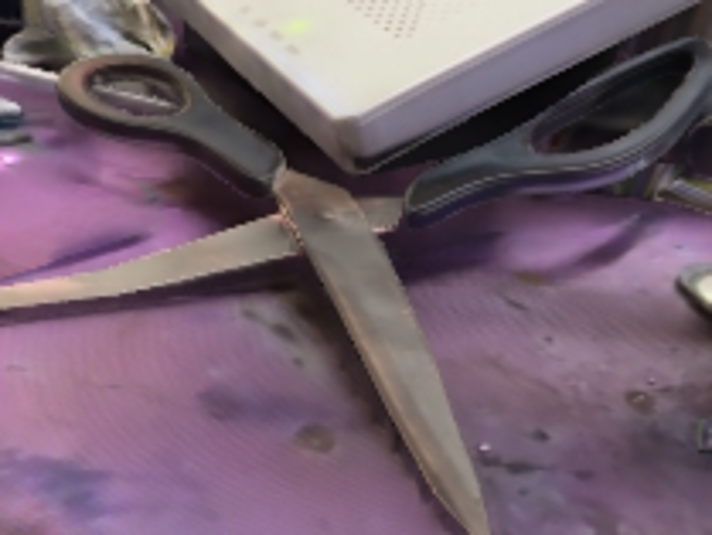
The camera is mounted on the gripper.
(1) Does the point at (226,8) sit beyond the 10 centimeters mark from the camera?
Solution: yep
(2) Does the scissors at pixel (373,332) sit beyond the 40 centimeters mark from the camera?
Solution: nope
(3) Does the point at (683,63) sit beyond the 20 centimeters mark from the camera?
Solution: yep
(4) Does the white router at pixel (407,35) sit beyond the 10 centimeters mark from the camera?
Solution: yep
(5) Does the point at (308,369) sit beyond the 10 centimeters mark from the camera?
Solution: yep
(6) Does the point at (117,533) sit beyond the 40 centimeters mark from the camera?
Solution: nope
